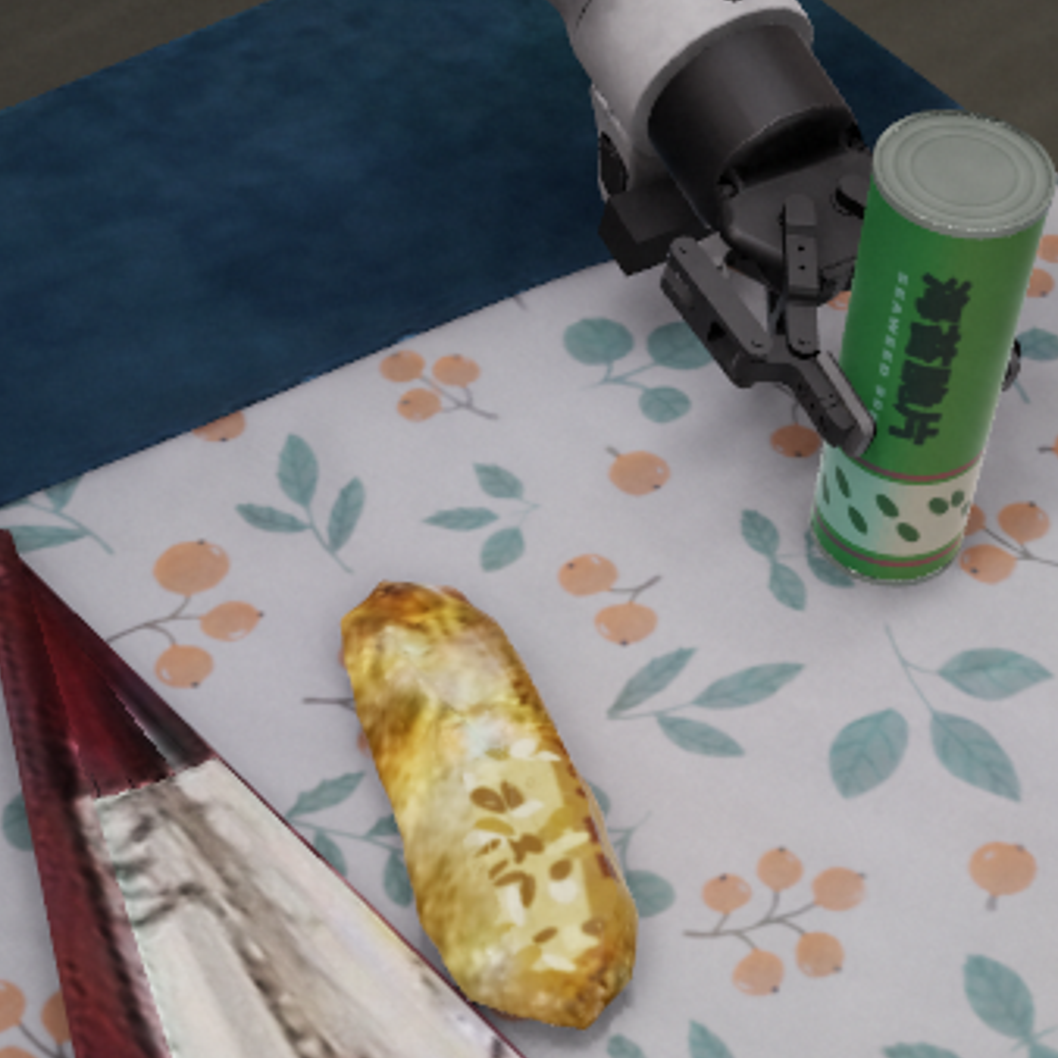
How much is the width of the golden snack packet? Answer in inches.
2.7 inches
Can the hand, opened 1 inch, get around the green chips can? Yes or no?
no
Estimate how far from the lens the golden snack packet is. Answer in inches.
31.5 inches
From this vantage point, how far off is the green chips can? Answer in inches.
33.2 inches
